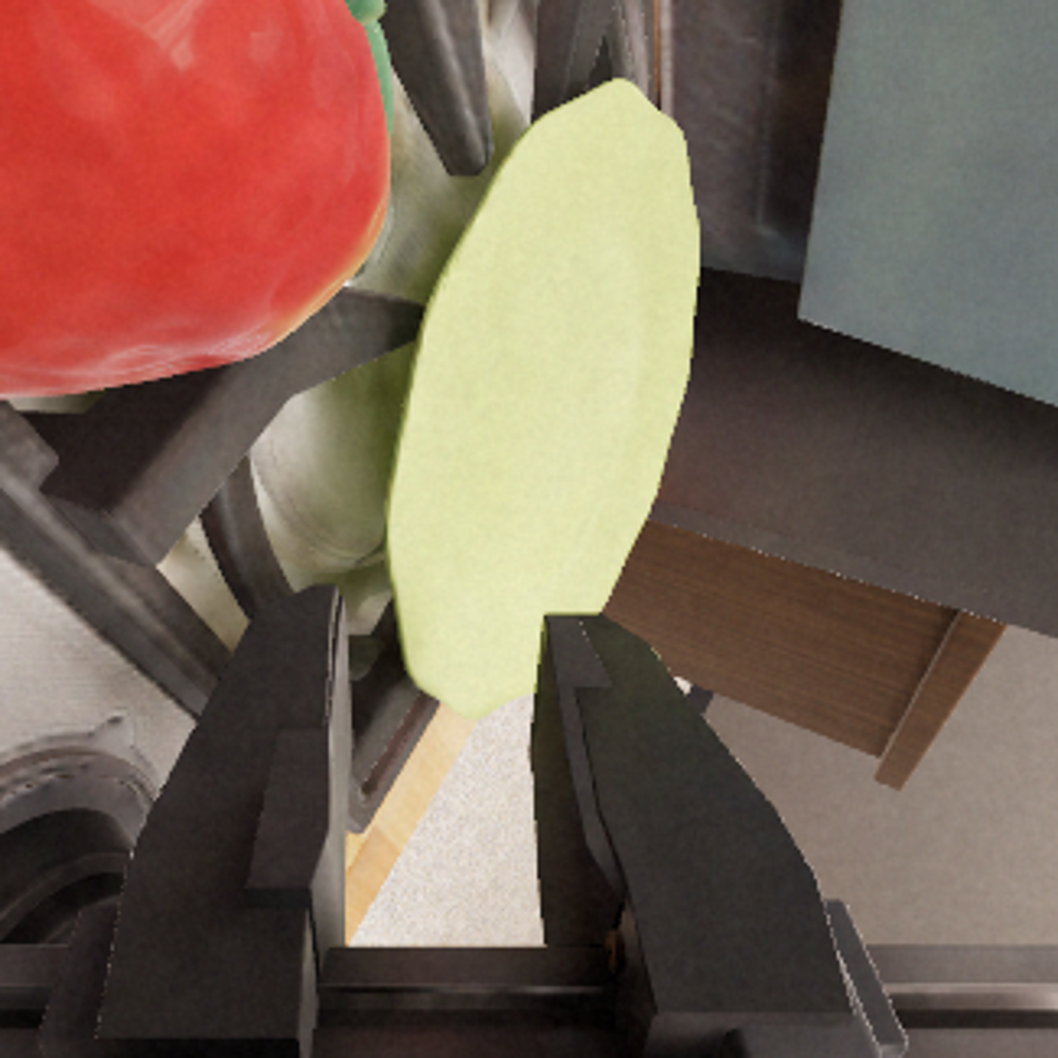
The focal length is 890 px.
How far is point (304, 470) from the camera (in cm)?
12.0
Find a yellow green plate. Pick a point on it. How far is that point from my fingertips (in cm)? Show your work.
Where the fingertips would meet: pixel (447, 691), depth ≈ 10.2 cm
Yellow green plate: pixel (535, 323), depth ≈ 12.4 cm
Ahead = object depth − fingertip depth = 12.4 − 10.2 = 2.2 cm
Right of the fingertips ≈ 1.3 cm
Down from the fingertips ≈ -4.9 cm
Distance = √(ahead² + right² + down²) = √(2.2² + 1.3² + (-4.9)²) = 5.5 cm
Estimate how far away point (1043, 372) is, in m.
0.187
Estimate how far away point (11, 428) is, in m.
0.077
